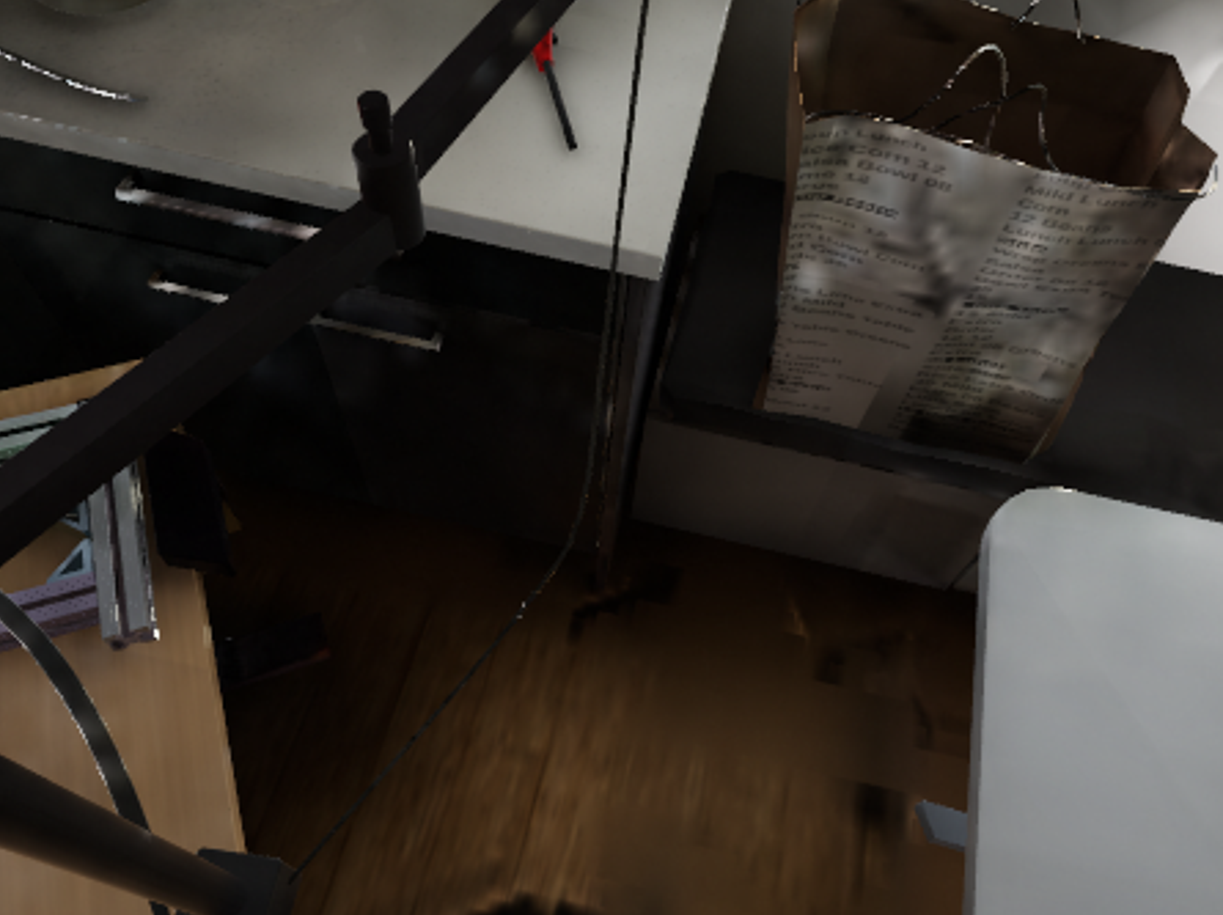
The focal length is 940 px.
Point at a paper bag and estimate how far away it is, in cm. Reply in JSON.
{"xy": [952, 314], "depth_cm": 115.6}
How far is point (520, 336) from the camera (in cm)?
116.3
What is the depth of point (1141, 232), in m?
1.010
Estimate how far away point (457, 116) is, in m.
0.452
